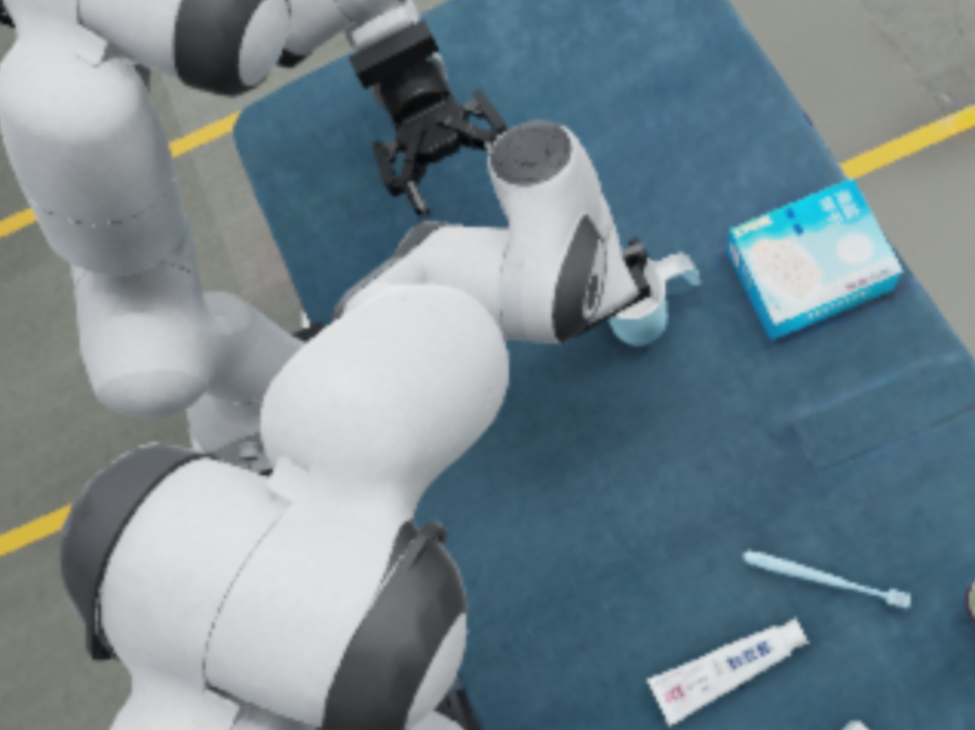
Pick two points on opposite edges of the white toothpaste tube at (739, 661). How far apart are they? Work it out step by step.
Real span ≈ 15.7 cm
Edge pixels: (659, 702), (784, 639)
Apparent span = √((784 − 659)² + (702 − 639)²) = 140 px
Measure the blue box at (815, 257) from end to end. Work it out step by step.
Real span ≈ 17.2 cm
Edge pixels: (745, 287), (881, 230)
Apparent span = √((881 − 745)² + (287 − 230)²) = 147 px
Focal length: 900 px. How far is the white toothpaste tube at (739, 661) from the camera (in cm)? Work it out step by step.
Distance = focal length × real span / apparent span = 900 × 15.7 / 140 = 100.9 cm
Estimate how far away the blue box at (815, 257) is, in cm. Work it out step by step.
Distance = focal length × real span / apparent span = 900 × 17.2 / 147 = 105.3 cm
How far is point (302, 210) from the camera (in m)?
1.269
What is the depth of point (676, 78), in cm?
122.9
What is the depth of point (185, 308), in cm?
83.8
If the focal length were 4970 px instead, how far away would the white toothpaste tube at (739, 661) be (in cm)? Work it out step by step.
Distance = focal length × real span / apparent span = 4970 × 15.7 / 140 = 557.4 cm
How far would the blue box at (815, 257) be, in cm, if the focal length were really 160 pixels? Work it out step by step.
Distance = focal length × real span / apparent span = 160 × 17.2 / 147 = 18.7 cm
